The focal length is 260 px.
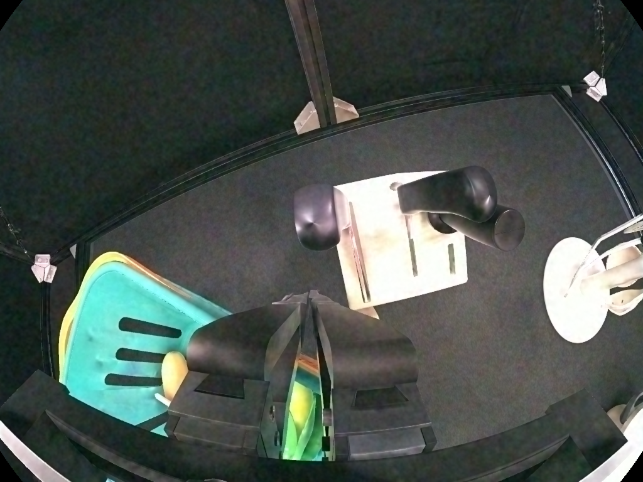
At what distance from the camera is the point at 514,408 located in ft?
0.577

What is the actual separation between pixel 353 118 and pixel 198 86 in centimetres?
17.5

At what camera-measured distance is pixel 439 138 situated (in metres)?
0.283

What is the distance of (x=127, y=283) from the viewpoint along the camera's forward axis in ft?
0.538

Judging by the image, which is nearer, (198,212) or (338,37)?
(338,37)

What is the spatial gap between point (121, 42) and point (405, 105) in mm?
311

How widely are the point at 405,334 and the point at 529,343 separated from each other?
136 millimetres

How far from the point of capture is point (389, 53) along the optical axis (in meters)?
0.230

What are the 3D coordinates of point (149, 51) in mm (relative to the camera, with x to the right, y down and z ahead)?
(-149, -164, 153)

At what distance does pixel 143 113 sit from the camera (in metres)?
0.208

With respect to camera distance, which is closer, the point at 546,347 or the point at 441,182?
the point at 441,182

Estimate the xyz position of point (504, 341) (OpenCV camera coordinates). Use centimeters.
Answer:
(17.8, 9.8, 20.2)

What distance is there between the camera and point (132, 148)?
0.791 feet

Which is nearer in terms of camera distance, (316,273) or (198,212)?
(316,273)

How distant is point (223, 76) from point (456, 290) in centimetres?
30.5

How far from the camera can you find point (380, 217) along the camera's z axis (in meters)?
0.127

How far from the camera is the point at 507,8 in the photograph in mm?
167
